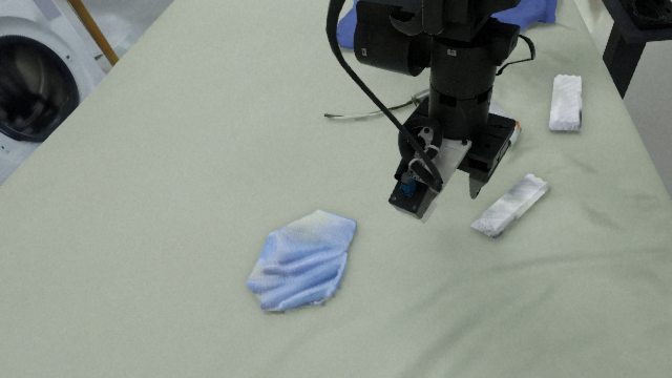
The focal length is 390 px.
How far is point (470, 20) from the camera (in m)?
0.276
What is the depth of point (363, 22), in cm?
36.0
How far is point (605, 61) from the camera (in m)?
0.853
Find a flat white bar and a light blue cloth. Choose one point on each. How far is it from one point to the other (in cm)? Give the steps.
Flat white bar: pixel (569, 114), depth: about 58.5 cm
Light blue cloth: pixel (291, 279), depth: about 49.6 cm
Difference across the image: about 46.4 cm
Depth difference = 58.5 - 49.6 = 8.9 cm
Total distance = sqrt(difference across the image^2 + depth difference^2) = sqrt(46.4^2 + 8.9^2) = 47.2 cm
